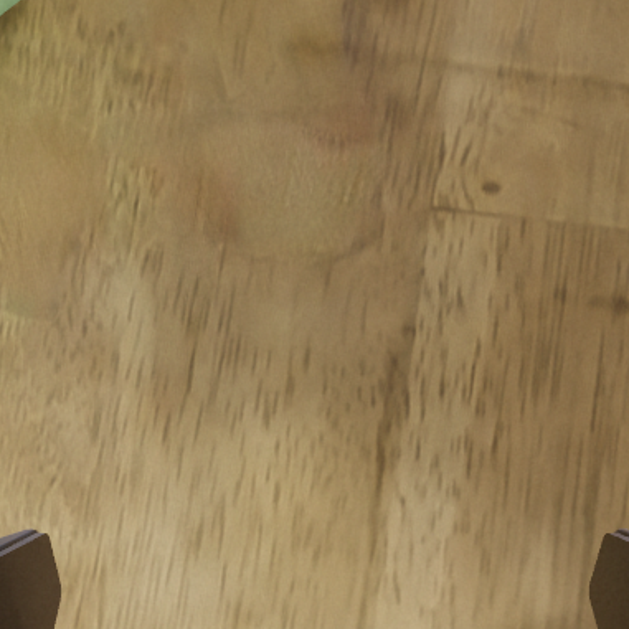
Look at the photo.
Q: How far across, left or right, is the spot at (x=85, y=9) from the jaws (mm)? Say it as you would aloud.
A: forty-nine millimetres to the left
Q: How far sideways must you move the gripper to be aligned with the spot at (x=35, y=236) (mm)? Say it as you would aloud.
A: sixty millimetres to the left
